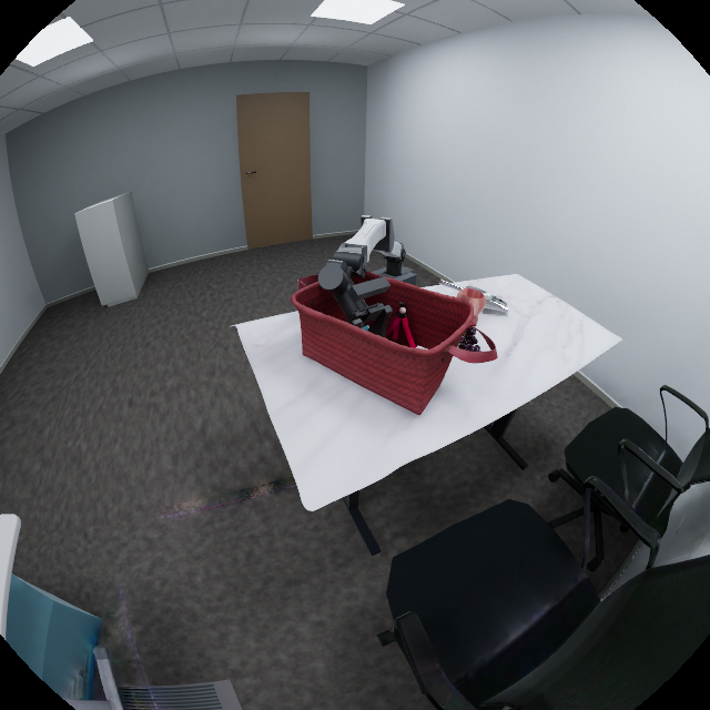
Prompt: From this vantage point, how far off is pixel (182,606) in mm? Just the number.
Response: 759

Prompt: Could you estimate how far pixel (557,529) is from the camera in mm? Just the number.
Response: 1012

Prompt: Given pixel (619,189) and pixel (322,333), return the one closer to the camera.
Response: pixel (322,333)

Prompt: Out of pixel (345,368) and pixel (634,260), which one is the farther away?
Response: pixel (634,260)

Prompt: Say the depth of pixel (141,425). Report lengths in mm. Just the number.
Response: 1443

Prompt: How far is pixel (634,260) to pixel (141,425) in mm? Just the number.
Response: 2995

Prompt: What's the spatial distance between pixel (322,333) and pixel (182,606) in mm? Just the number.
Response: 1134

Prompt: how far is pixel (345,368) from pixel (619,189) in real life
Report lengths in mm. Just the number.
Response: 1909

